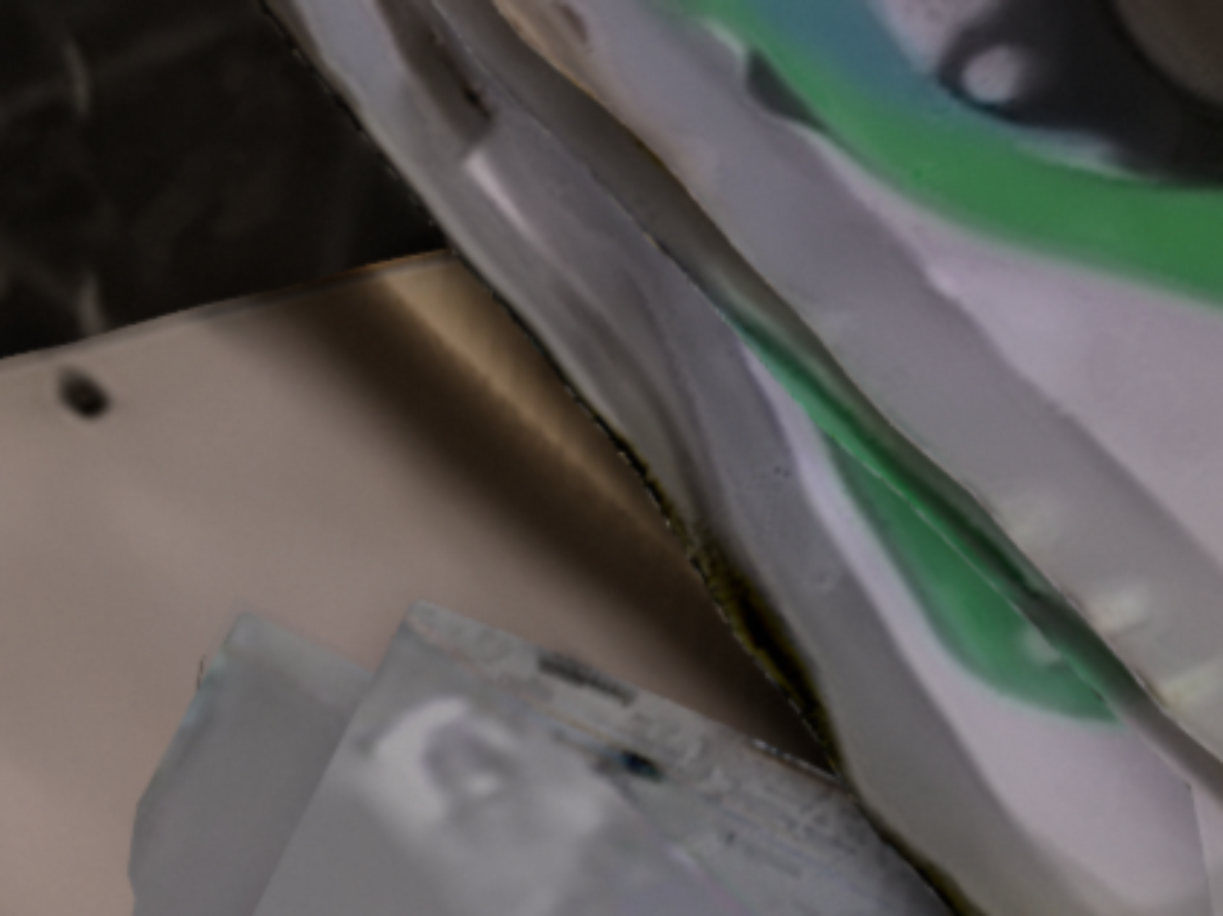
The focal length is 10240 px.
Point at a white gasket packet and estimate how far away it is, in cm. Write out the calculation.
Position in the image: (230, 755)
Endpoints: (136, 814), (266, 879)
Size in the image = √((266 − 136)² + (879 − 814)²) = 145 px
Actual size ≈ 2.5 cm
Distance from the camera = focal length × actual size / size in the image = 10240 × 2.5 / 145 = 176.6 cm
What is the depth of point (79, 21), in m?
1.853
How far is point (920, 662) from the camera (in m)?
1.446
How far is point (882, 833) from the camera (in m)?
1.428
